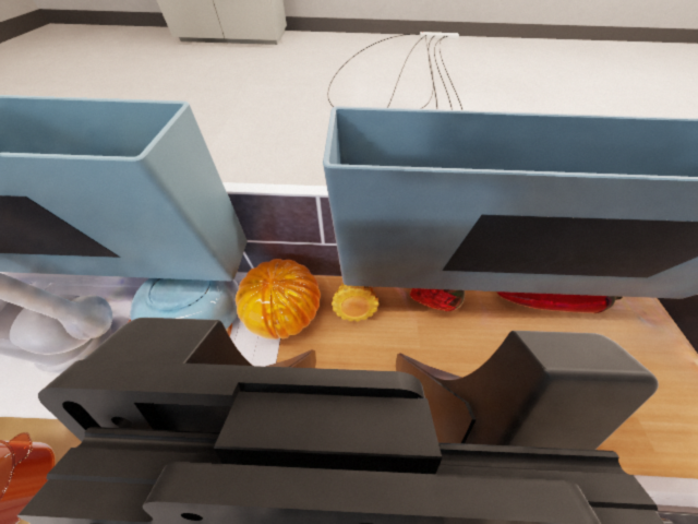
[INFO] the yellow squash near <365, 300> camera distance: 19.7cm
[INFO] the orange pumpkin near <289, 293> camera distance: 17.6cm
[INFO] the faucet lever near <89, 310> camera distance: 16.0cm
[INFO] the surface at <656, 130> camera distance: 11.2cm
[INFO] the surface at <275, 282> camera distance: 17.8cm
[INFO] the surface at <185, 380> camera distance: 3.8cm
